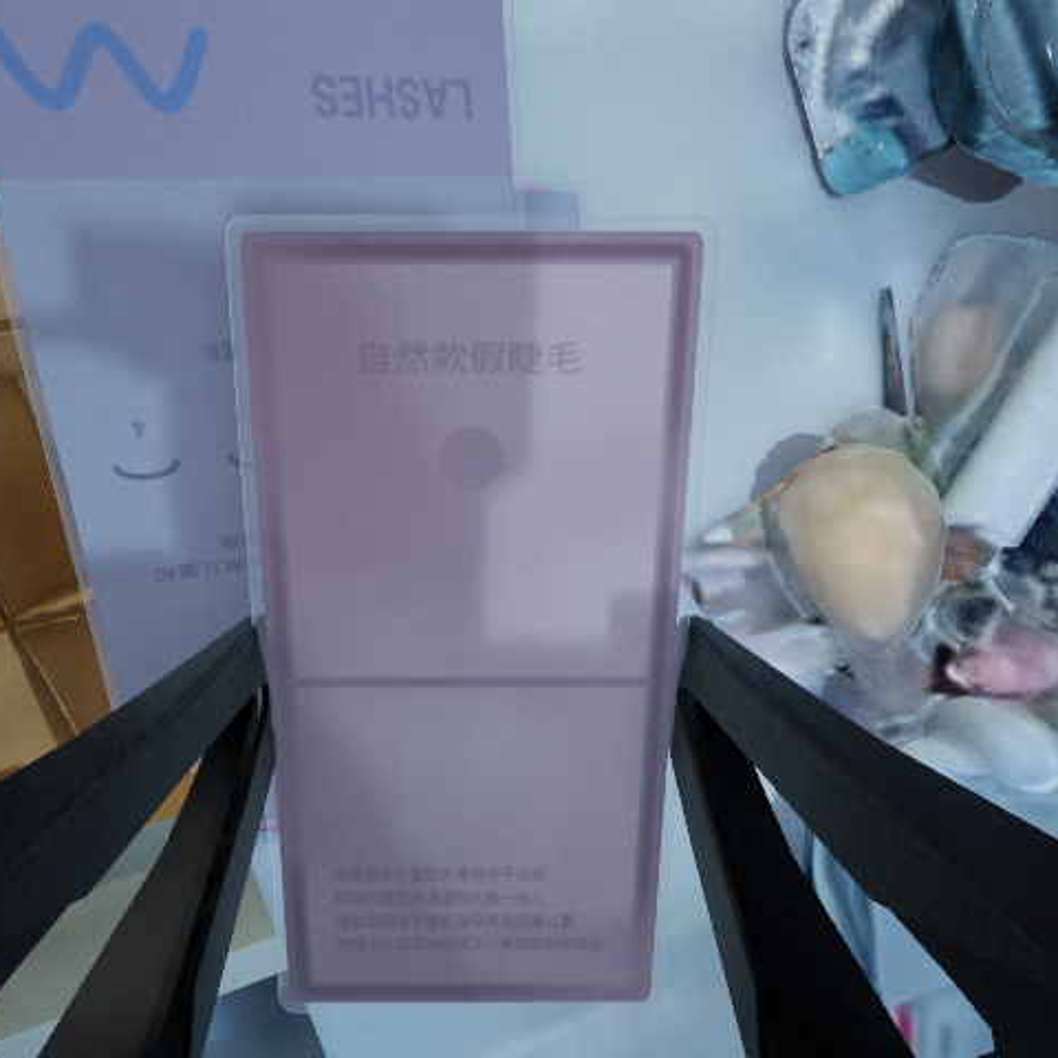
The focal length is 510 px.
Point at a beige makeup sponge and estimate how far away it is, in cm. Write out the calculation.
Location: (880, 530)
Opposite edges: (807, 460), (921, 612)
Size in the image = √((921 - 807)² + (612 - 460)²) = 190 px
Physical size ≈ 5.6 cm
Depth = focal length · physical size / size in the image = 510 · 5.6 / 190 = 15.0 cm
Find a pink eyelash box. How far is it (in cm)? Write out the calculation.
Location: (413, 671)
Opposite edges: (471, 216), (471, 1011)
Size in the image = 1011 - 216 = 795 px
Physical size ≈ 13.9 cm
Depth = focal length · physical size / size in the image = 510 · 13.9 / 795 = 8.9 cm
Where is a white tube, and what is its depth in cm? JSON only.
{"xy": [1023, 468], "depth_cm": 16.3}
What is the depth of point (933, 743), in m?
0.193
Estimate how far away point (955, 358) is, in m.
0.177
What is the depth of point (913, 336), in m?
0.179
